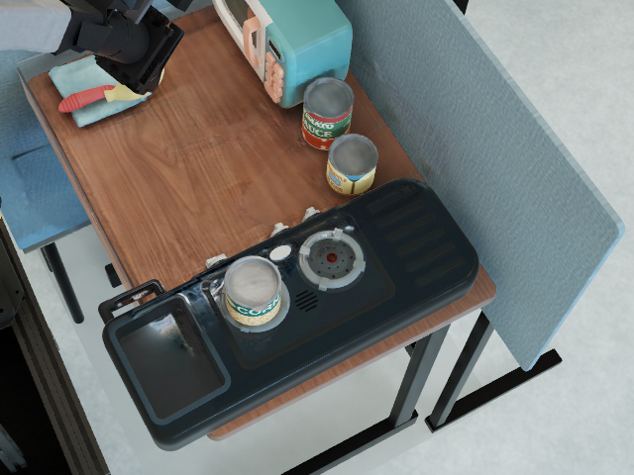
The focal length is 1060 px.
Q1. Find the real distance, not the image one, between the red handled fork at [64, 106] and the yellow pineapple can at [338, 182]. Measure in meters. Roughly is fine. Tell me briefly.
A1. Best guess: 0.4 metres.

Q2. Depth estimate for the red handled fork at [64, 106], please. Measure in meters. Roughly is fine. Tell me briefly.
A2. 1.4 metres.

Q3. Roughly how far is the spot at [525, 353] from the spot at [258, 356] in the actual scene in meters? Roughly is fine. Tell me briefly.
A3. 0.4 metres or so.

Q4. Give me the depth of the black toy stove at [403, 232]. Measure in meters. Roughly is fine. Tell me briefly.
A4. Maybe 1.3 metres.

